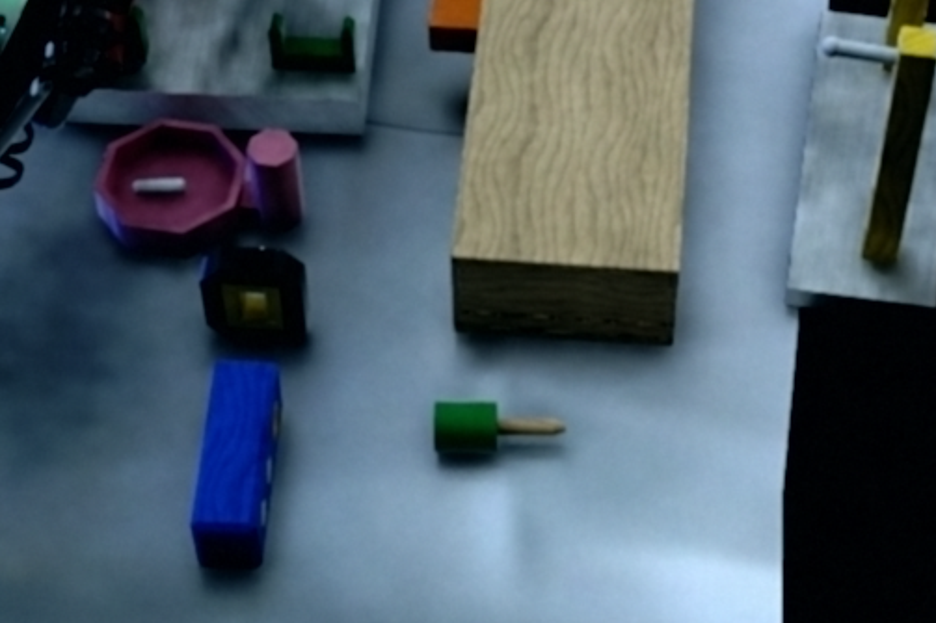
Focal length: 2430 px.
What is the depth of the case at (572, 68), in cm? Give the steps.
True span ≈ 8.4 cm
Edge pixels: (474, 63), (690, 74)
Apparent span = √((690 - 474)² + (74 - 63)²) = 216 px
Depth = focal length × true span / apparent span = 2430 × 8.4 / 216 = 94.5 cm
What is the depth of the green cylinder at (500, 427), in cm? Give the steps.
True span ≈ 4.8 cm
Edge pixels: (433, 425), (565, 429)
Apparent span = √((565 - 433)² + (429 - 425)²) = 132 px
Depth = focal length × true span / apparent span = 2430 × 4.8 / 132 = 88.4 cm
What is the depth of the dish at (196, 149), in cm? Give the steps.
True span ≈ 8.1 cm
Edge pixels: (97, 181), (303, 200)
Apparent span = √((303 - 97)² + (200 - 181)²) = 207 px
Depth = focal length × true span / apparent span = 2430 × 8.1 / 207 = 95.1 cm
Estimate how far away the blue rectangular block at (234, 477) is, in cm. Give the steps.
True span ≈ 7.7 cm
Edge pixels: (223, 567), (249, 361)
Apparent span = √((249 - 223)² + (567 - 361)²) = 208 px
Depth = focal length × true span / apparent span = 2430 × 7.7 / 208 = 90.0 cm
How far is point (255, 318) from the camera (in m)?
0.91
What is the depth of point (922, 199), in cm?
95.4
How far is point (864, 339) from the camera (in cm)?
93.4
